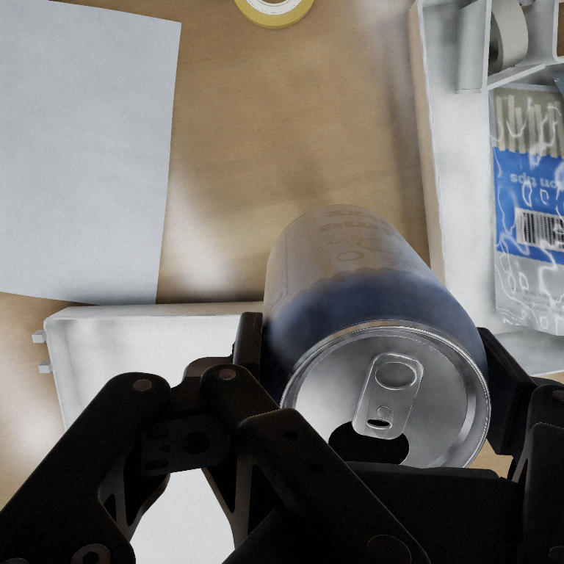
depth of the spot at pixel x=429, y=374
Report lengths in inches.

5.0

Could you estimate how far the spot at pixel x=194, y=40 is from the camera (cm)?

26.3

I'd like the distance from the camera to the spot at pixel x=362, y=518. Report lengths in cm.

7.3

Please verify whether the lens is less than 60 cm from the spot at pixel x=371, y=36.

yes

